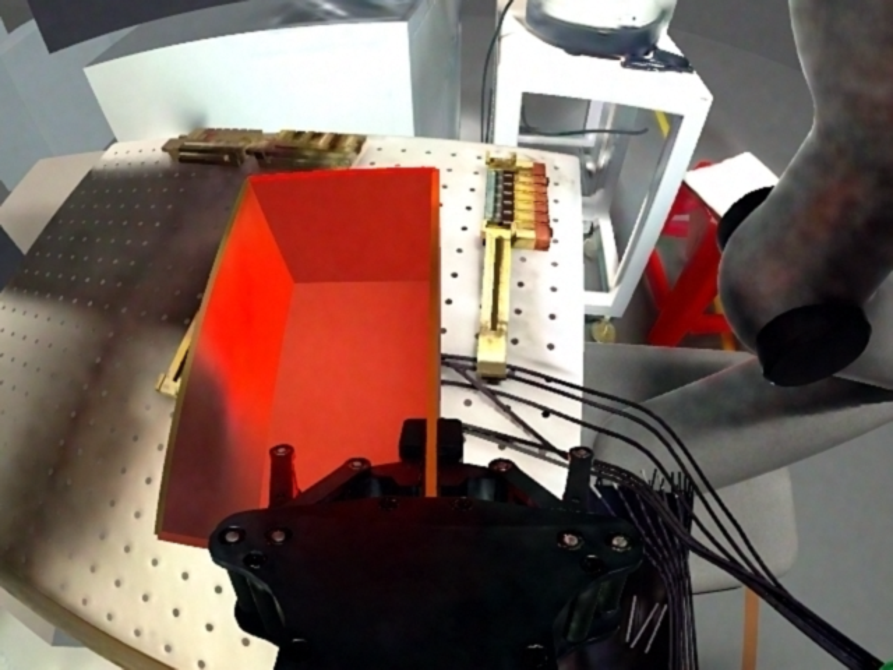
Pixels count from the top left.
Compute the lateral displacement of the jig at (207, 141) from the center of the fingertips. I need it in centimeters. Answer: Left: 25.2 cm
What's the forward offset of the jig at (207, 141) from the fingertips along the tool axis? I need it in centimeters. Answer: 32.9 cm
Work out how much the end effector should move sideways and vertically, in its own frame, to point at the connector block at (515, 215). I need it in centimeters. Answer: Right: 5.9 cm, up: 6.6 cm
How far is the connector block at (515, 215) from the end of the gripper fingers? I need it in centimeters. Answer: 25.2 cm
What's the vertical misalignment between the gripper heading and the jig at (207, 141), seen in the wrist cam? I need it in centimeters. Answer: Up: 15.6 cm
